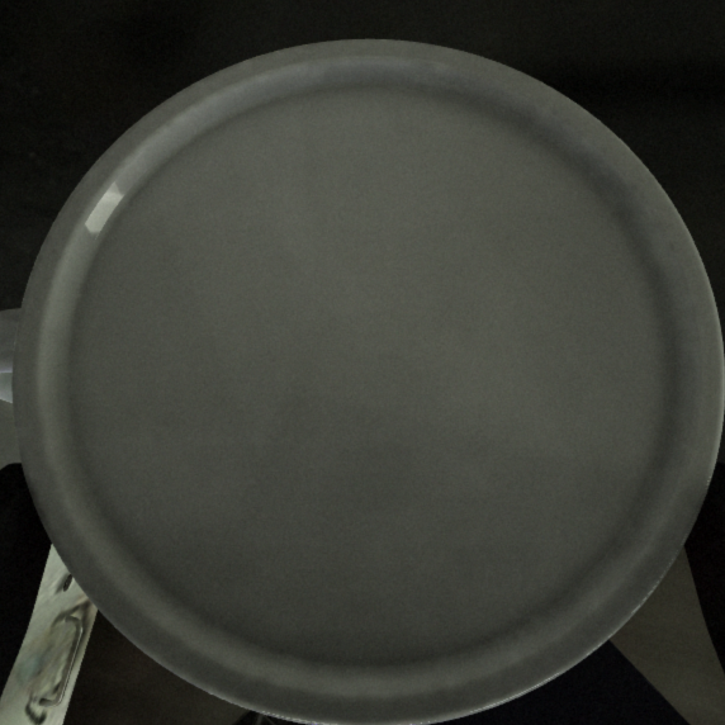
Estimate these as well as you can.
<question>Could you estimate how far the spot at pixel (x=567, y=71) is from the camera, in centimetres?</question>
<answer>It's roughly 32.5 centimetres from the lens.</answer>
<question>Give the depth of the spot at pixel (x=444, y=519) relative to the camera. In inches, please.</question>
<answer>Around 3.7 inches.</answer>
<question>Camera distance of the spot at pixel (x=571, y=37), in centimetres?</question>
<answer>32.6 centimetres from the camera.</answer>
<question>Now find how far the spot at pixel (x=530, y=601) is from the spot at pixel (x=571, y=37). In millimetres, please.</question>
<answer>About 299 millimetres apart.</answer>
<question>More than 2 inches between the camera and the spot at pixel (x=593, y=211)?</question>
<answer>yes</answer>
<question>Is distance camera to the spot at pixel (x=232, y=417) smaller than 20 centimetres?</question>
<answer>yes</answer>
